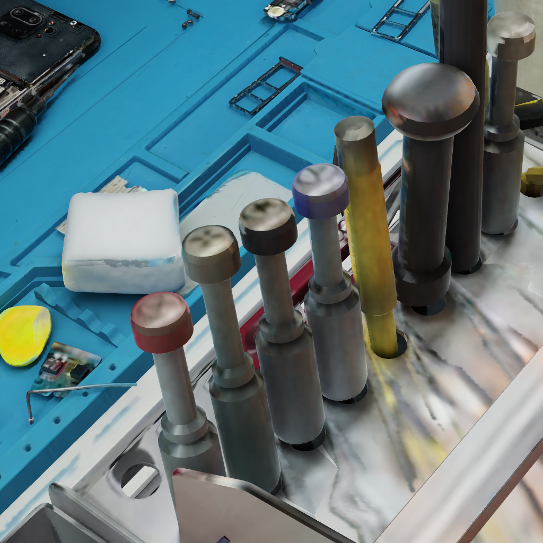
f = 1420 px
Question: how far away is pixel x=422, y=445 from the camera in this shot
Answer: 40.6 centimetres

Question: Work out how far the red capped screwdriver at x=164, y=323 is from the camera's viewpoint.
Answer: 33.3 centimetres

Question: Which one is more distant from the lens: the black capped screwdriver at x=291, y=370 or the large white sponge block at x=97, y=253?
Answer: the large white sponge block

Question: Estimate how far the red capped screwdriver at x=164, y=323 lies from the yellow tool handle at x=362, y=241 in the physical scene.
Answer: 8.1 centimetres

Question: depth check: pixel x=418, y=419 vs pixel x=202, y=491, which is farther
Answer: pixel x=418, y=419

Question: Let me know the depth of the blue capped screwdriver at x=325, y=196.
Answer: 36.1 centimetres

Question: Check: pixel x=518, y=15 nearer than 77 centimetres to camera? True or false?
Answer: true

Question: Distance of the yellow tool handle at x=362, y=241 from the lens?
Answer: 39.3 centimetres

